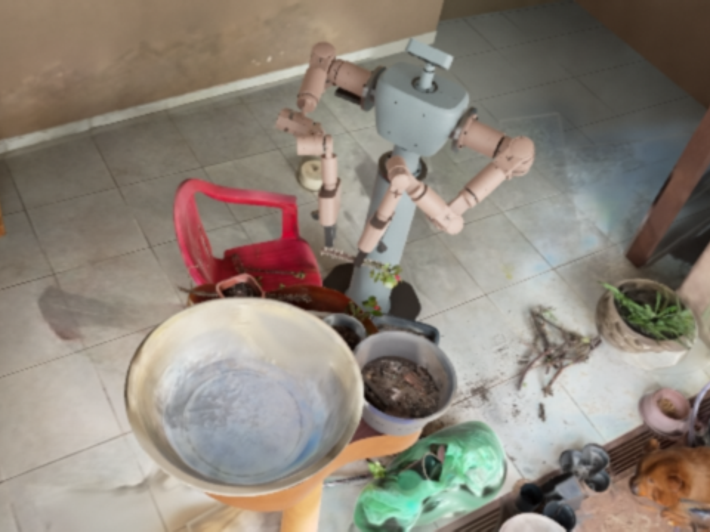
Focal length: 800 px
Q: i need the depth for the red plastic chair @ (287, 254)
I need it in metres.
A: approx. 3.17 metres
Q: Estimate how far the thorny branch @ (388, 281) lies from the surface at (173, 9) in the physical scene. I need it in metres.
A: approx. 2.09 metres
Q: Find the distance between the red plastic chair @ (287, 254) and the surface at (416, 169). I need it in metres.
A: approx. 0.62 metres
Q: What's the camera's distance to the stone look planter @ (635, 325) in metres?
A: approx. 3.53 metres
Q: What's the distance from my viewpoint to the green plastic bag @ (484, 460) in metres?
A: approx. 2.81 metres
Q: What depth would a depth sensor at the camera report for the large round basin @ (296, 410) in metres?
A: approx. 2.22 metres
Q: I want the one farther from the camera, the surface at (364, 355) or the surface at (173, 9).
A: the surface at (173, 9)
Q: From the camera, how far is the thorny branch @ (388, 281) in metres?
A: approx. 2.52 metres
